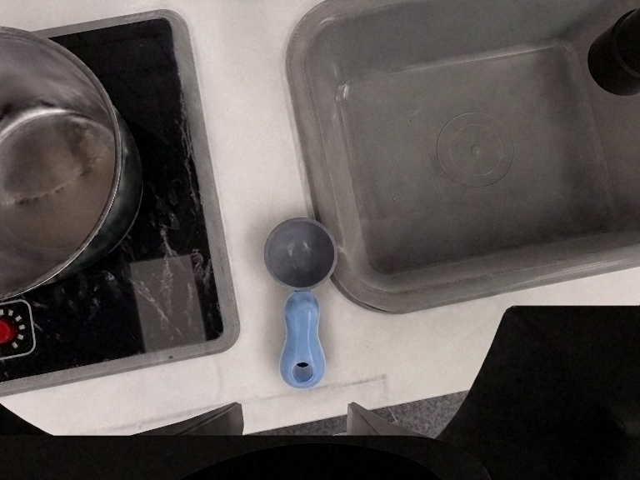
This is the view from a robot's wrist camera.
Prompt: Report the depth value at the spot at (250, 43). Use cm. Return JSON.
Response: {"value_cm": 21}

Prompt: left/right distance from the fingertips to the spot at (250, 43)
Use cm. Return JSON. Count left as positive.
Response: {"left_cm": 3}

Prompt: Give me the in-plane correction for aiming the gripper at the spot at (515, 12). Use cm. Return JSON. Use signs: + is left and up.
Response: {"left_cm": -13, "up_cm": 14}

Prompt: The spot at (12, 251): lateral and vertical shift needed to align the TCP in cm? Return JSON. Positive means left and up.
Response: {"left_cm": 16, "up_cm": 2}

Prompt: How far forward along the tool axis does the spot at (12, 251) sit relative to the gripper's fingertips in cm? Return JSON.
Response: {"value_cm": 8}

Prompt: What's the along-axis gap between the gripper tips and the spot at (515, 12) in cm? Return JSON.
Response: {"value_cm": 18}

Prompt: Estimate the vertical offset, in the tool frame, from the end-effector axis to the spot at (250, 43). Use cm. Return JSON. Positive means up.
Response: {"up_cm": 12}

